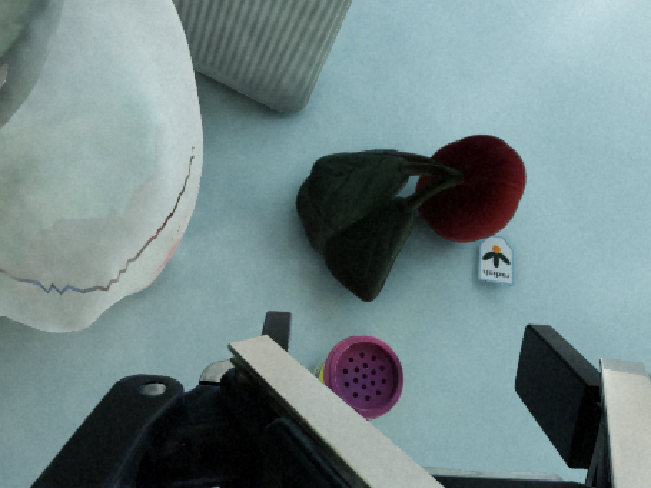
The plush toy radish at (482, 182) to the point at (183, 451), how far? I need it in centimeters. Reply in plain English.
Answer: They're about 34.7 centimeters apart.
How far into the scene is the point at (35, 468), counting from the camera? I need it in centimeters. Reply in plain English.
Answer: I'd say 31.1 centimeters.
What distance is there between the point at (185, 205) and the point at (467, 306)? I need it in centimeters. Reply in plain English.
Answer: roughly 27.6 centimeters
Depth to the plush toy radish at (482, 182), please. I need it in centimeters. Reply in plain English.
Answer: Estimated at 41.3 centimeters.
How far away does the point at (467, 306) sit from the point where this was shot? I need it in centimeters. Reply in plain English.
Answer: I'd say 45.2 centimeters.
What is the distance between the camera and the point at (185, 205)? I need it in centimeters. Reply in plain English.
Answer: Around 25.0 centimeters.
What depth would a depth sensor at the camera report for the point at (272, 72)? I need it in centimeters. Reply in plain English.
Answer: That's 41.8 centimeters.
